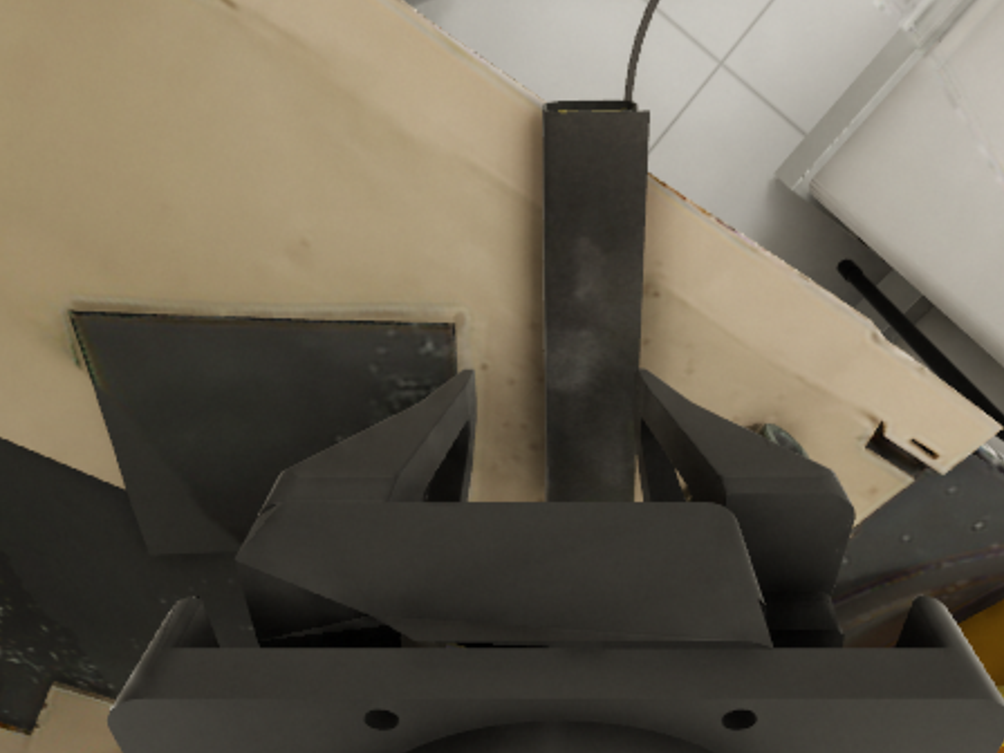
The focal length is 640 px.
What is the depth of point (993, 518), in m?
0.242
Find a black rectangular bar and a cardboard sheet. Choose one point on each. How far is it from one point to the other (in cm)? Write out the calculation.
Black rectangular bar: at (595, 135), depth ≈ 15.5 cm
Cardboard sheet: at (296, 90), depth ≈ 16.5 cm
Gap across the image ≈ 7.7 cm
Depth gap = 16.5 - 15.5 = 1.0 cm
Straight-line distance = √(gap across the image² + depth gap²) = √(7.7² + 1.0²) = 7.8 cm
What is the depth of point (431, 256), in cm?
18.7
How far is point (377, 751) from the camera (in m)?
0.075
